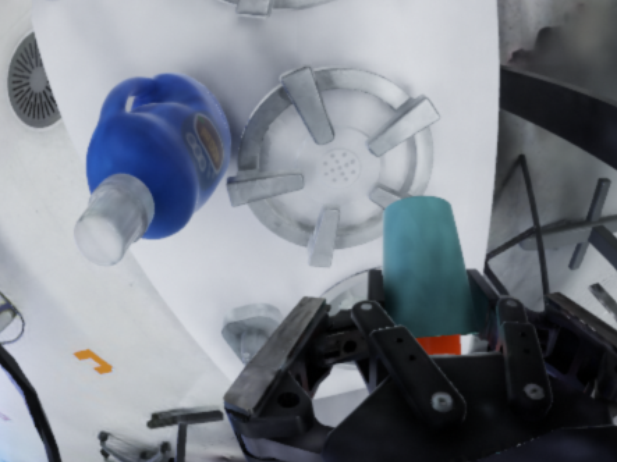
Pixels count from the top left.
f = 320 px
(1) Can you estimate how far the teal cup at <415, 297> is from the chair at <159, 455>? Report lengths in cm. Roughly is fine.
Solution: 197 cm
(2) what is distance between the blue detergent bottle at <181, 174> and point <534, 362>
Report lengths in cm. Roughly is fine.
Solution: 13 cm
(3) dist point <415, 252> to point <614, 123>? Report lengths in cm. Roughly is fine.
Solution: 36 cm
